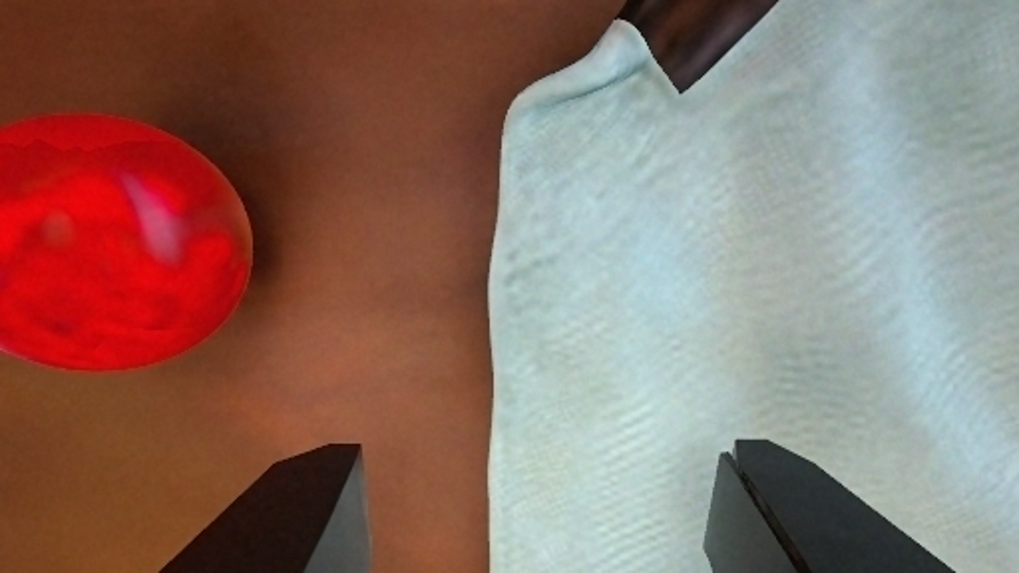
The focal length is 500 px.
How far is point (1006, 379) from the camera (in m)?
0.088
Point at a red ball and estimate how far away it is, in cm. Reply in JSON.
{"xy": [142, 241], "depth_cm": 7.5}
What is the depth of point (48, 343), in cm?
7.4
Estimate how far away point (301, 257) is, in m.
0.109
